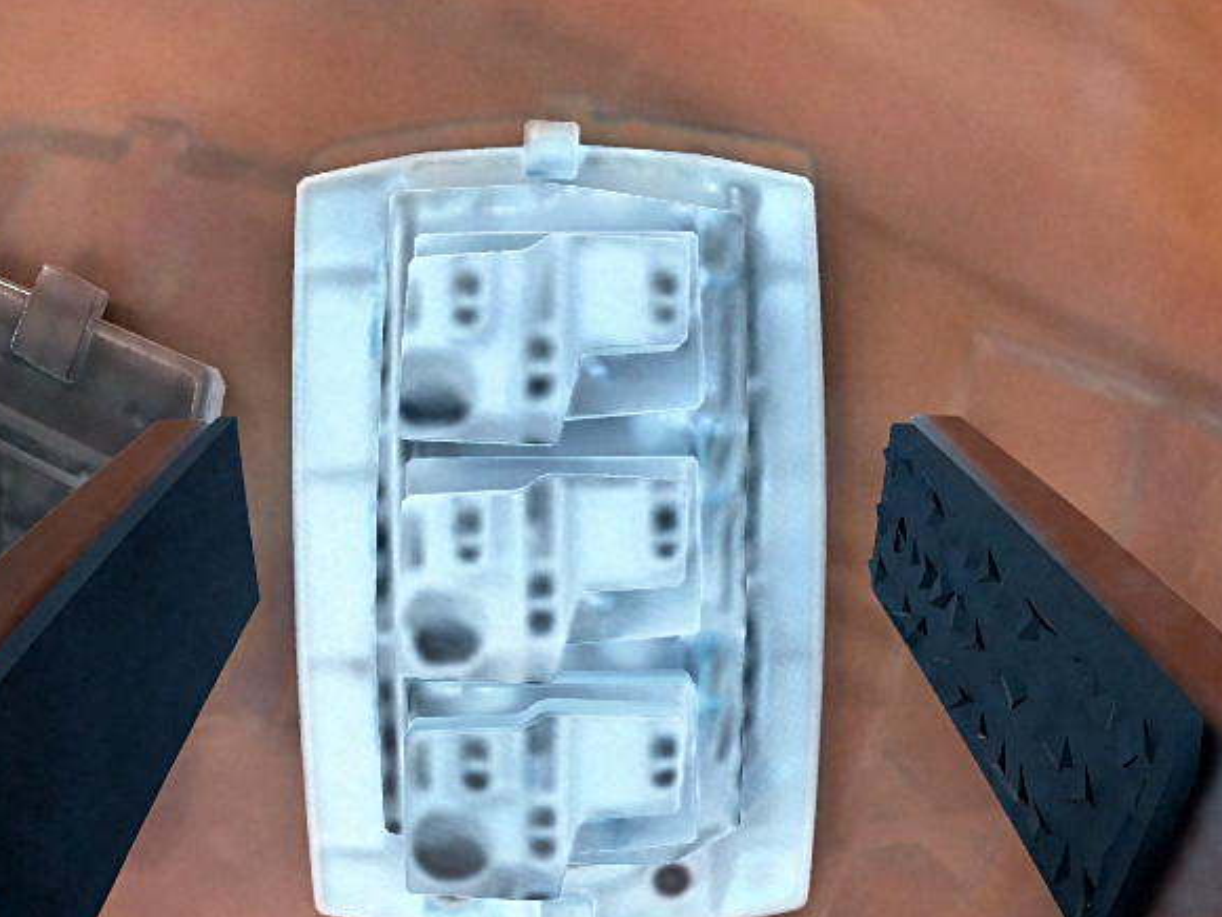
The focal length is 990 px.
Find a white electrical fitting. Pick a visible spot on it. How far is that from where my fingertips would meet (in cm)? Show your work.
Where the fingertips would meet: at (561, 509), depth ~ 9.7 cm
White electrical fitting: at (613, 657), depth ~ 12.3 cm
Ahead = object depth - fingertip depth = 12.3 - 9.7 = 2.6 cm
Right of the fingertips ~ 0.7 cm
Down from the fingertips ~ 1.9 cm
Straight-line distance = sqrt(ahead**2 + right**2 + down**2) = sqrt(2.6**2 + 0.7**2 + 1.9**2) = 3.3 cm
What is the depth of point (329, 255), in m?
0.131
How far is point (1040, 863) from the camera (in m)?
0.059
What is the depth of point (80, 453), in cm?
12.9
